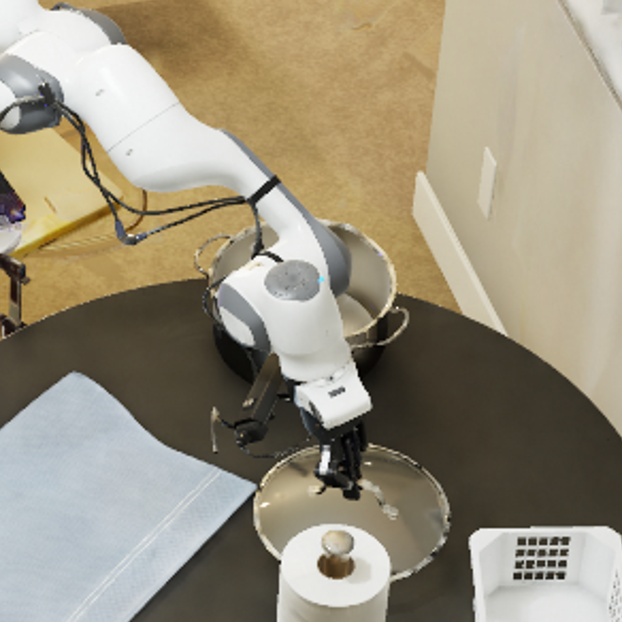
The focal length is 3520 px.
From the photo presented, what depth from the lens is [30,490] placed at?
180.55 inches

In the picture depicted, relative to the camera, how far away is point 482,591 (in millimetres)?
4356

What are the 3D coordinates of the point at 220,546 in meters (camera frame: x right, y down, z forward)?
(-0.117, 0.303, 4.533)

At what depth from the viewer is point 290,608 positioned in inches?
162.25

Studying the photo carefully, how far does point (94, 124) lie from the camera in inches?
171.42

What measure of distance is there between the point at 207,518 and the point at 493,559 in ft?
1.262

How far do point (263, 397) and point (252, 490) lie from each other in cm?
25.1

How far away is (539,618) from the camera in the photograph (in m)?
4.459

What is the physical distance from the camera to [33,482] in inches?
181.00

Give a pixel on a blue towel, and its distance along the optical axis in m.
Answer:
(9, 557), 4.499 m

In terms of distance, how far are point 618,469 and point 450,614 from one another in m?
0.352

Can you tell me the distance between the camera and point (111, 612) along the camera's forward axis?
14.557 feet

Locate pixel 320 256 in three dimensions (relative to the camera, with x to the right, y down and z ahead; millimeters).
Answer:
(12, -67, 4373)

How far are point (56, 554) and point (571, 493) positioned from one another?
0.685 m

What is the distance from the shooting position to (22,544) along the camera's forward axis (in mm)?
4516
